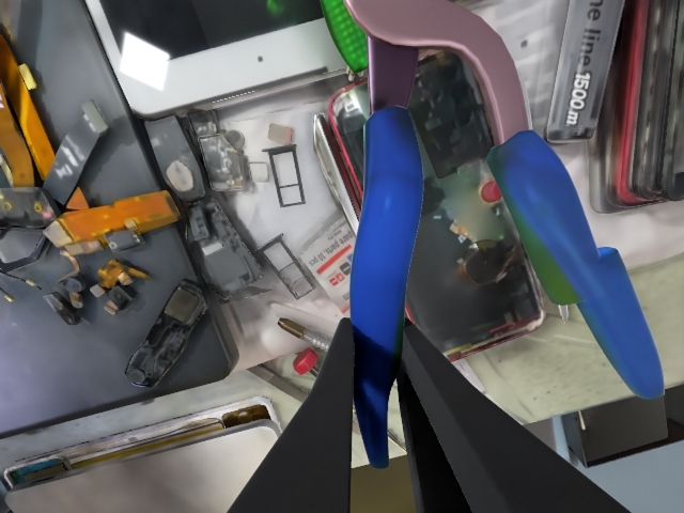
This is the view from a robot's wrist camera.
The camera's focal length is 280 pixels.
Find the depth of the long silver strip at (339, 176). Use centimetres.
15 cm
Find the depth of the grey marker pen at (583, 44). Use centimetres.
13 cm
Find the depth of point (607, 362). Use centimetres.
21 cm
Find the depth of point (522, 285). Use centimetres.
17 cm
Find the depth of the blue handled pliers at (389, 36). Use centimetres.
6 cm
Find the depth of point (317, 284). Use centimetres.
17 cm
